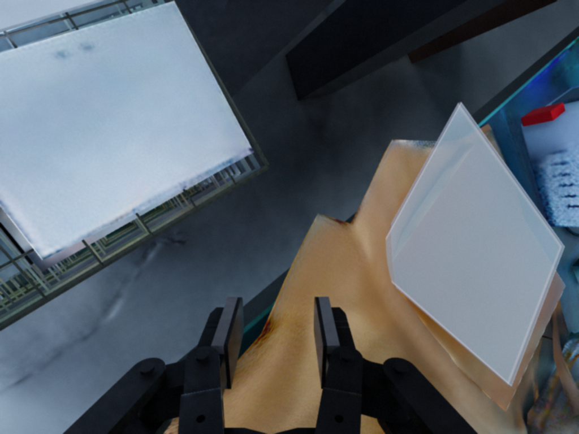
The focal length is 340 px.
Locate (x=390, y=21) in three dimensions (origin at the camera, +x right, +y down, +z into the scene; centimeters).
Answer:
(20.6, -39.9, 68.8)

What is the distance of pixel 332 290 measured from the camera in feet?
0.699

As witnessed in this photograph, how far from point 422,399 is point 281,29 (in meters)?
0.452

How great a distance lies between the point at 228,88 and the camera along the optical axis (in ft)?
2.159

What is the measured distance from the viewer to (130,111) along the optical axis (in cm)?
33.4

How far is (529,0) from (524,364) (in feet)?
3.307

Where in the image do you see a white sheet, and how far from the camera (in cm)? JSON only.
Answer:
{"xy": [70, 155], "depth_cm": 31.2}

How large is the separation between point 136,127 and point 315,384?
286 millimetres

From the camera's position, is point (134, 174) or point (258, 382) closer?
point (258, 382)

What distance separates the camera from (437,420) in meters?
0.101

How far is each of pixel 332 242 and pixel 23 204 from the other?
0.274 m

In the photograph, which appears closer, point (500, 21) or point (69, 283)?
point (69, 283)

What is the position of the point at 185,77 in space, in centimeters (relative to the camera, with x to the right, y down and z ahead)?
(-11.0, -14.7, 35.8)

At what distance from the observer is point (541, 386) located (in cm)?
37.9

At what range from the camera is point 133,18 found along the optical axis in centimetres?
33.4

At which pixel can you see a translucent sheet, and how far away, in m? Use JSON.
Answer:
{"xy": [497, 255], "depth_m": 0.321}

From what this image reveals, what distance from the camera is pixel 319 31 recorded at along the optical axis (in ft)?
2.873

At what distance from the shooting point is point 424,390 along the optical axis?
11.1cm

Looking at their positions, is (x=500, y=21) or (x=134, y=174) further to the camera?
(x=500, y=21)
